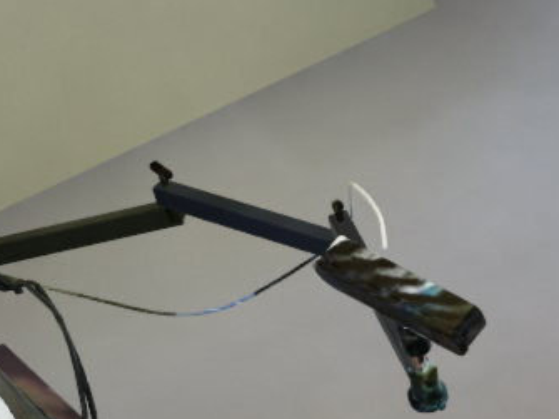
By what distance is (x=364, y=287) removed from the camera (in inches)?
77.08

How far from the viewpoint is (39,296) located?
72.41 inches

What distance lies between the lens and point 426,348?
198.9cm

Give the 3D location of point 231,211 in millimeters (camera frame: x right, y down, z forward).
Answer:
(-49, 2, 2295)

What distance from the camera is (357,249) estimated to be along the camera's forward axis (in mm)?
1985

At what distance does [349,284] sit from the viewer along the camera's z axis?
196.8cm

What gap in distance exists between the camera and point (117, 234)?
2382 mm

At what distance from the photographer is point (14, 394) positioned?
5.662 feet

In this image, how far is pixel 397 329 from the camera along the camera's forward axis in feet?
6.515

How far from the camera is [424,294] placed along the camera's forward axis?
1.934m
